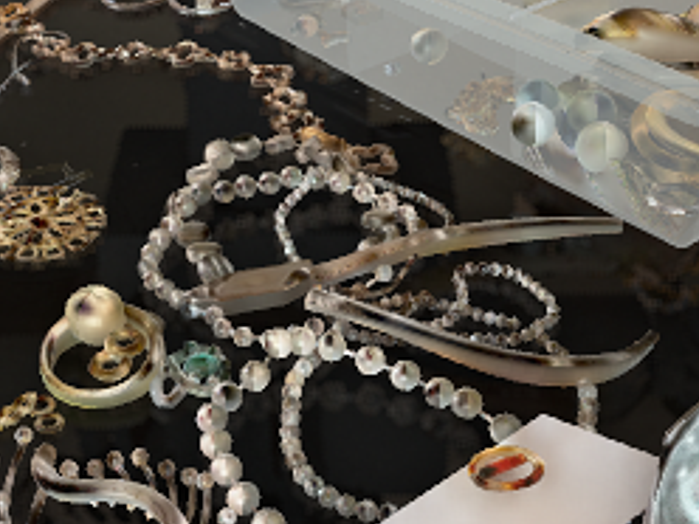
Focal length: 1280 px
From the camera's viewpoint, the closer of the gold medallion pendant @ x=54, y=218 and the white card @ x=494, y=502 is the white card.
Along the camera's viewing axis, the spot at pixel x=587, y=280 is 30.5 centimeters out.
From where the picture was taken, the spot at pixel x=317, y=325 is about 28.1 centimeters away.
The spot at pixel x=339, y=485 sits 24.9 centimeters from the camera.
